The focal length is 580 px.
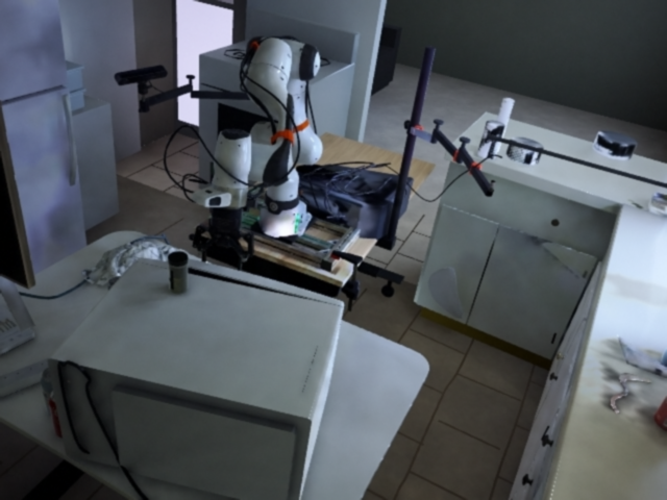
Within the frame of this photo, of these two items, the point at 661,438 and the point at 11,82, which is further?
the point at 11,82

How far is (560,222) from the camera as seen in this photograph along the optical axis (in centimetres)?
251.2

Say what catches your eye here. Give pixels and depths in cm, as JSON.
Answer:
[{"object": "wavy slender stick", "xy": [630, 378], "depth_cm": 143.3}, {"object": "white microwave", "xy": [171, 376], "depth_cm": 111.8}, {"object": "whitish angular sheet", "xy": [632, 357], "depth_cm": 149.8}]

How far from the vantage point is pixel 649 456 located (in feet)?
4.065

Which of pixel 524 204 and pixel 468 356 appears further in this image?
pixel 468 356

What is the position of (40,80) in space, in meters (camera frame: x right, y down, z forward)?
(-1.140, -0.658, 2.243)

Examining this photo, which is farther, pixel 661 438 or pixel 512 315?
pixel 512 315

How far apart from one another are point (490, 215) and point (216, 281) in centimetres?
163.0

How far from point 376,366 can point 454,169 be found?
1.279 metres

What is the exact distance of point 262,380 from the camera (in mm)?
1140

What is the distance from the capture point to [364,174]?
2356 mm

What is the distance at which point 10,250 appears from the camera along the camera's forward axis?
991 millimetres

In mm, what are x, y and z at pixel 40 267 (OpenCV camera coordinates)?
(-1312, 77, 2581)

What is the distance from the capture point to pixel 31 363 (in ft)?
4.930

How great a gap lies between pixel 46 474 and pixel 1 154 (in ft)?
5.224

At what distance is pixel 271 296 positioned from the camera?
4.494 feet

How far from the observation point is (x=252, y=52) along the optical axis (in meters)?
1.610

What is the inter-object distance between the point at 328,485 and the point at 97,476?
20.12 inches
